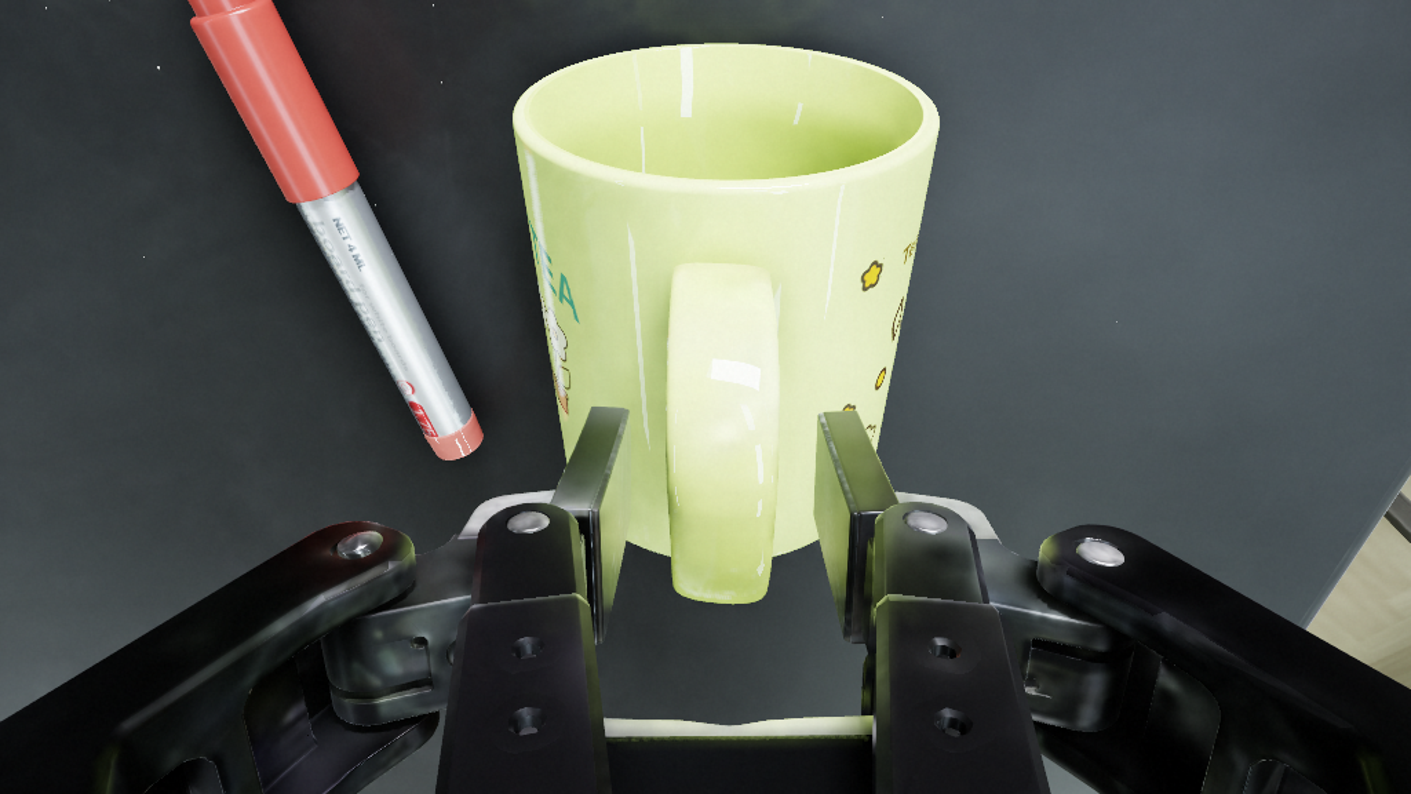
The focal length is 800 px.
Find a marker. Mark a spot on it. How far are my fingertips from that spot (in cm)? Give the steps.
Where the fingertips would meet: at (722, 463), depth ≈ 14.4 cm
Marker: at (394, 341), depth ≈ 22.8 cm
Forward = object depth − fingertip depth = 22.8 − 14.4 = 8.4 cm
Right of the fingertips ≈ -9.1 cm
Down from the fingertips ≈ -2.8 cm
Straight-line distance = √(forward² + right² + down²) = √(8.4² + (-9.1)² + (-2.8)²) = 12.7 cm
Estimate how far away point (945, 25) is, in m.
0.197
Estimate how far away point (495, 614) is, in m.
0.073
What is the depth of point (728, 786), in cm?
6.3
